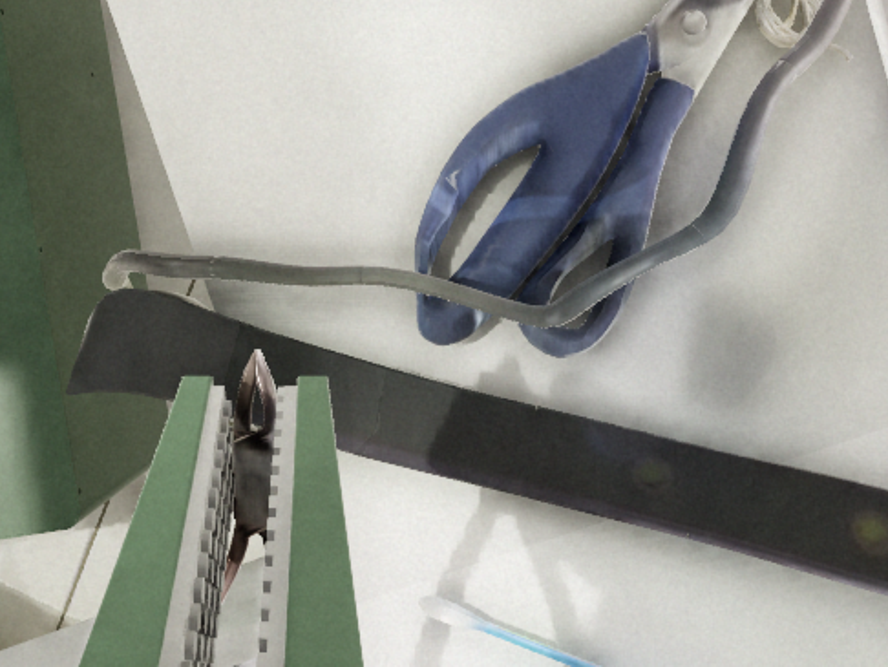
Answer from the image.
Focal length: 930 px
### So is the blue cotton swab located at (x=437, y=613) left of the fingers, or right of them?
right

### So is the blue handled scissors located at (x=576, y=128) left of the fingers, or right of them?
right

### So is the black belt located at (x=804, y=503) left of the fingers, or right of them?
right

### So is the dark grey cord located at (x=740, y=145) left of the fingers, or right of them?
right

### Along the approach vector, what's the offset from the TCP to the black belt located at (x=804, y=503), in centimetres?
3.1

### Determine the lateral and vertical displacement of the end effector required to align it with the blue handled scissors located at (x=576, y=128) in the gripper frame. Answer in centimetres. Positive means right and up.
[6.7, 2.7]

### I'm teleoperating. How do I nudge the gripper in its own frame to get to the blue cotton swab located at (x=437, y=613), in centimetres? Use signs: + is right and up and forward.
[3.7, -7.2, 3.1]

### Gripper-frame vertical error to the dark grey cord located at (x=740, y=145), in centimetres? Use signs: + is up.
3.3

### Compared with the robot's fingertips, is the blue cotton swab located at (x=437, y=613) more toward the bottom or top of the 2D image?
bottom

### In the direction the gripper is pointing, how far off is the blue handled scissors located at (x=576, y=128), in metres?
0.077

